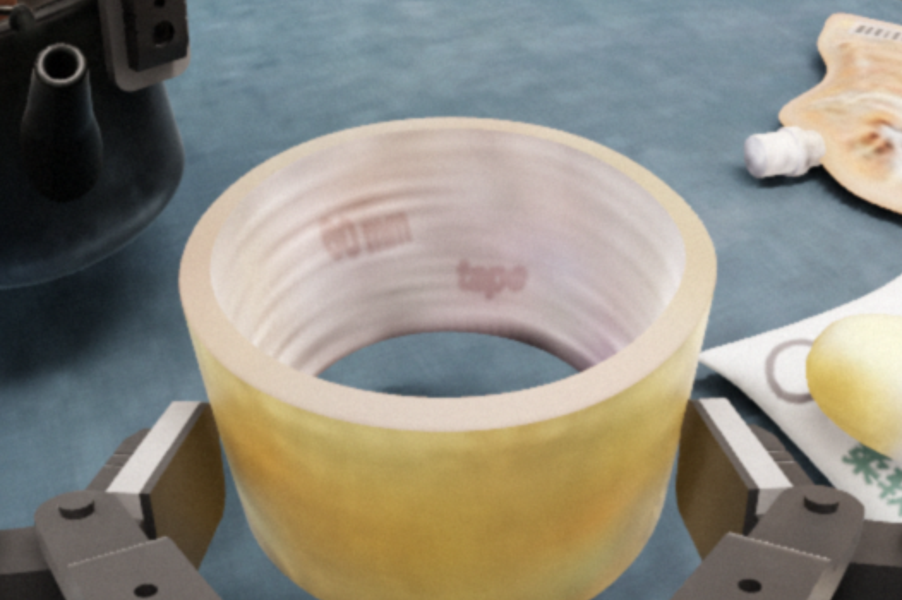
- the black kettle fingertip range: 12.9 centimetres
